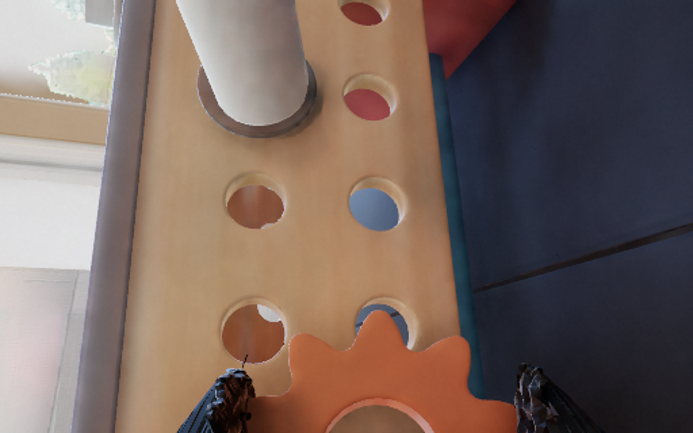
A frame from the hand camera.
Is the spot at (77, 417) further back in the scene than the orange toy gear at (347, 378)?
Yes.
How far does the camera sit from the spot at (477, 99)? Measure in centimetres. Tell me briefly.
The spot at (477, 99) sits 26.6 cm from the camera.
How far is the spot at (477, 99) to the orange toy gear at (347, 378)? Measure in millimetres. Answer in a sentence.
As the crow flies, the spot at (477, 99) to the orange toy gear at (347, 378) is 194 mm.
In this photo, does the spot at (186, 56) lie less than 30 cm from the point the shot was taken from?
Yes.
